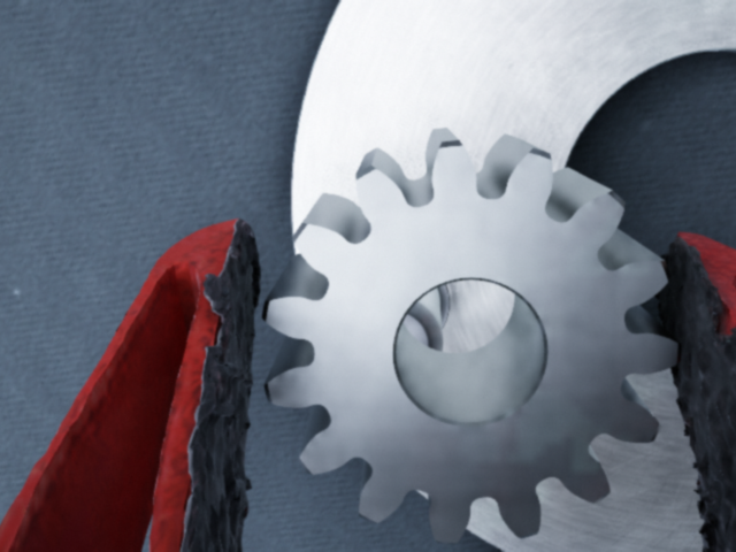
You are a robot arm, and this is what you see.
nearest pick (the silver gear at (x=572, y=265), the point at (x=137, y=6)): the silver gear at (x=572, y=265)
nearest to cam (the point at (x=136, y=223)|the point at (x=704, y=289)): the point at (x=704, y=289)
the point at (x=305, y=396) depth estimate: 3.7 inches
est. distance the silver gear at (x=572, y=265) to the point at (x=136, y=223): 3.7 inches
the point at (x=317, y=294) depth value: 3.7 inches
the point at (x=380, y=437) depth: 3.7 inches
